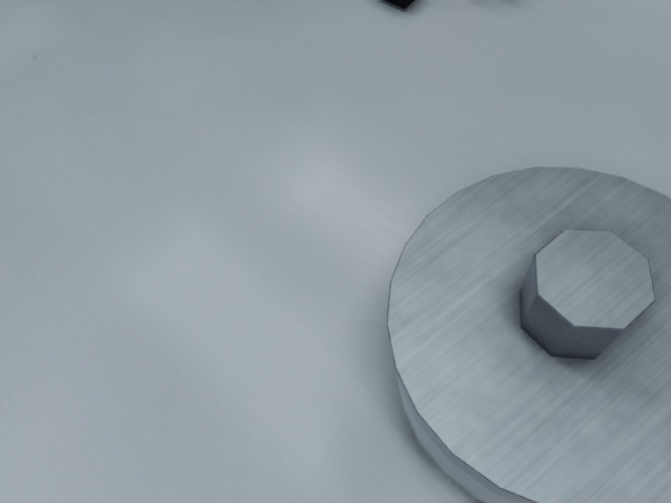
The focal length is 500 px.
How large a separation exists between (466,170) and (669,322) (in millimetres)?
110

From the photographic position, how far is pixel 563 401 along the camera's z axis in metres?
0.108

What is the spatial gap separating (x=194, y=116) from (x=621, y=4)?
0.212 metres

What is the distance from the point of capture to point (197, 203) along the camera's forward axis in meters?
0.222

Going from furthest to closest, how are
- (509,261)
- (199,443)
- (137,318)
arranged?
(137,318) > (199,443) > (509,261)

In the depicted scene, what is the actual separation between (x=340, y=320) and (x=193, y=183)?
9.6 centimetres

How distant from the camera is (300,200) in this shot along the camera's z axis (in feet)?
0.701

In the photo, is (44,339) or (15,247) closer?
(44,339)

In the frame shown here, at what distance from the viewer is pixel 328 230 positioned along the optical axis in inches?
8.04

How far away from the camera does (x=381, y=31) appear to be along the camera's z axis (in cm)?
25.5

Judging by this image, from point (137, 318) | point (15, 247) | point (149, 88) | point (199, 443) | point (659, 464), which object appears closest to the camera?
point (659, 464)

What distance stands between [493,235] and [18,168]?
0.232m

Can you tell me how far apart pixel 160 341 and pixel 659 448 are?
161mm

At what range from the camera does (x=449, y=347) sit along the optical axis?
11.8cm

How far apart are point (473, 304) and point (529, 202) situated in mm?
33

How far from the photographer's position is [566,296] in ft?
0.323

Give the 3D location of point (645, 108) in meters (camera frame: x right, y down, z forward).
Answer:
(0.130, -0.060, 0.207)

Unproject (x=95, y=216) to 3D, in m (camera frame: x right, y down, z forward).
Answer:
(-0.107, -0.016, 0.228)

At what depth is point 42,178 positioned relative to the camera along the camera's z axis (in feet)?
0.801

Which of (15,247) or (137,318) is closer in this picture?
(137,318)

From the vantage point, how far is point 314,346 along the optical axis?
0.182 meters

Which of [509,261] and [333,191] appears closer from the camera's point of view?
[509,261]

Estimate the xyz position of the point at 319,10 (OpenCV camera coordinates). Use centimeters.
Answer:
(-0.8, -12.9, 27.0)
